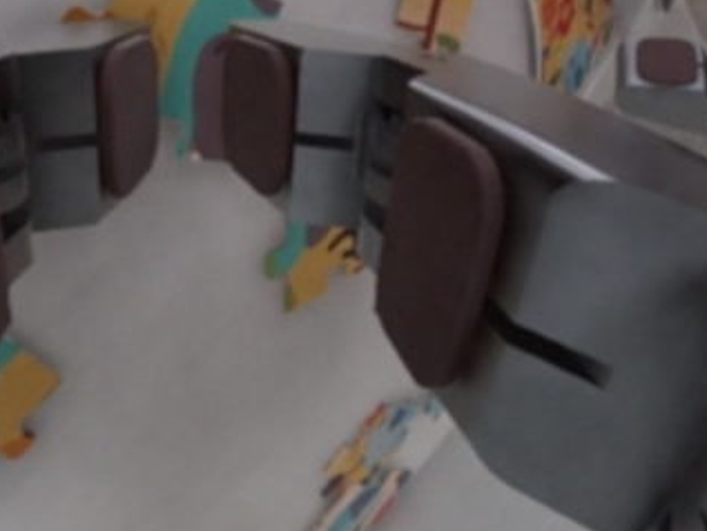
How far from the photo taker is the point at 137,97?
108mm

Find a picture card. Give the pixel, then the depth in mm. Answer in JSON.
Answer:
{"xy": [572, 25], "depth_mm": 343}

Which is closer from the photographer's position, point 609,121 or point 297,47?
point 609,121

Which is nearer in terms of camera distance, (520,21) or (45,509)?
(45,509)

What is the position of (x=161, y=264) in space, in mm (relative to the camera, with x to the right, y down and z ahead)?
(-58, 0, 177)

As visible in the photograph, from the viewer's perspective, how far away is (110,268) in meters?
0.162

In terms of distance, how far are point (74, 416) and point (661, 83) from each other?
0.276 metres

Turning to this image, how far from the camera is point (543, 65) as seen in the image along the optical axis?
325mm

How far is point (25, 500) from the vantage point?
6.82 inches

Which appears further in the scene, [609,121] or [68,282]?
[68,282]

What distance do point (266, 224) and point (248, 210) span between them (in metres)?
0.011

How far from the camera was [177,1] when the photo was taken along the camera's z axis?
0.461 feet

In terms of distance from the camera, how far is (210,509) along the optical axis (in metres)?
0.265

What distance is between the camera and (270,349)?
241 millimetres

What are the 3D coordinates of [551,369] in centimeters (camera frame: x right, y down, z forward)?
(2.0, 1.0, 5.8)

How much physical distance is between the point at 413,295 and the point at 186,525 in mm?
230

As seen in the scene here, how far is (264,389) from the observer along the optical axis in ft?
0.822

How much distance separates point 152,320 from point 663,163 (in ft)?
0.529
